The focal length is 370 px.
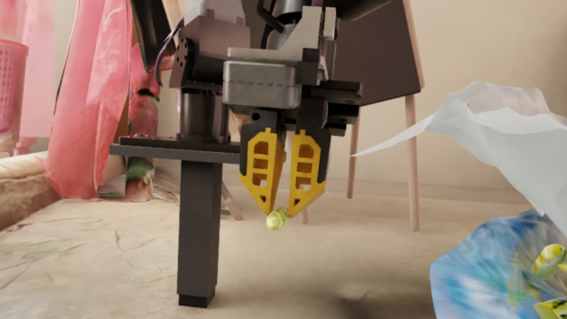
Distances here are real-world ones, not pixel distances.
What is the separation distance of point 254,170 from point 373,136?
1.53 m

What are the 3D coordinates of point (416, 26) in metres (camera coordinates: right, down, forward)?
(0.604, -0.604, 1.670)

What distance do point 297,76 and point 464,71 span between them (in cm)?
172.9

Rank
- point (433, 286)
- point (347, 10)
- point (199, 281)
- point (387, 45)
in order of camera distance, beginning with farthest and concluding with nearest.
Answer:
point (387, 45)
point (199, 281)
point (347, 10)
point (433, 286)

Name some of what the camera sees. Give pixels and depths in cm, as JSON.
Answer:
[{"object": "pea pod", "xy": [277, 218], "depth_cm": 25.3}]

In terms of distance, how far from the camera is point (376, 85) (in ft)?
2.68

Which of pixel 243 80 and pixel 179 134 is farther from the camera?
pixel 179 134

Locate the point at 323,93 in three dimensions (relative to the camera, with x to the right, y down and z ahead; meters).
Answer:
(0.029, -0.047, 0.263)

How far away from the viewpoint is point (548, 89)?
1.67 m

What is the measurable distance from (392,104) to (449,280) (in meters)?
1.61

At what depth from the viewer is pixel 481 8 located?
5.418 feet

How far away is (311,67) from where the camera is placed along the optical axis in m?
0.20

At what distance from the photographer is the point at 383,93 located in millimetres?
818

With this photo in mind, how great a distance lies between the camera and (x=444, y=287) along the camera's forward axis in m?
0.18

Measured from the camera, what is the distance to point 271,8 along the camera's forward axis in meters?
0.30

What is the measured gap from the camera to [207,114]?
1.460ft

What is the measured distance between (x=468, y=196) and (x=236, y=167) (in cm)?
100.9

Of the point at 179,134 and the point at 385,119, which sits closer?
the point at 179,134
